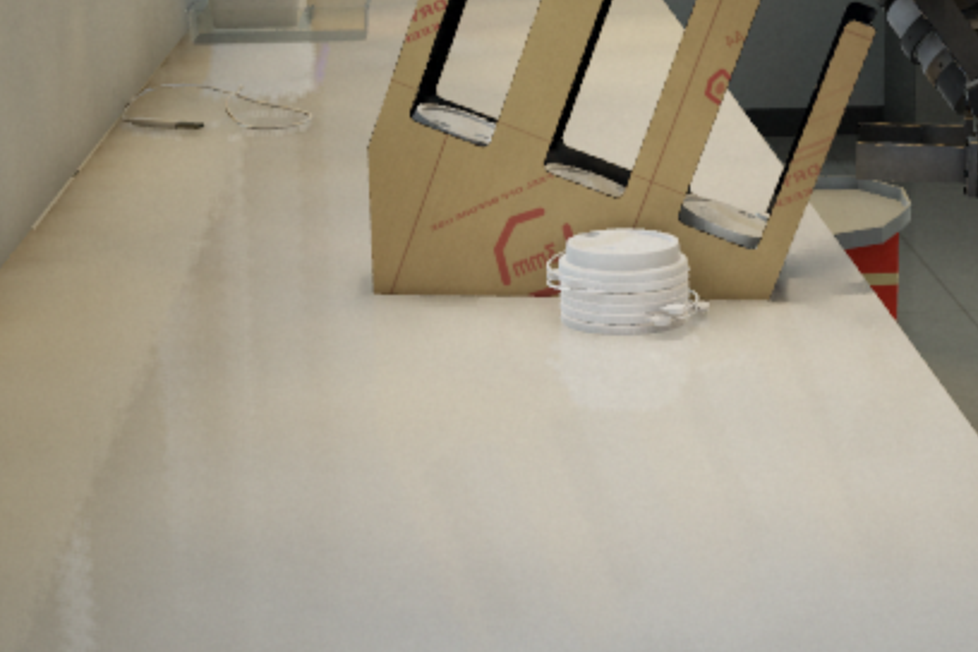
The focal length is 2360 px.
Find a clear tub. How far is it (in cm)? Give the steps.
Pixel: (272, 15)
Edges: (189, 22), (368, 18)
Size in pixels = sqrt((368 - 189)^2 + (22 - 18)^2) = 179 px
Physical size ≈ 22.6 cm
Depth = focal length * physical size / size in pixels = 2360 * 22.6 / 179 = 298.0 cm
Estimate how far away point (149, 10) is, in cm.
274.8
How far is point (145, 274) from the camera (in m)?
1.796
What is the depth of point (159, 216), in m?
1.995
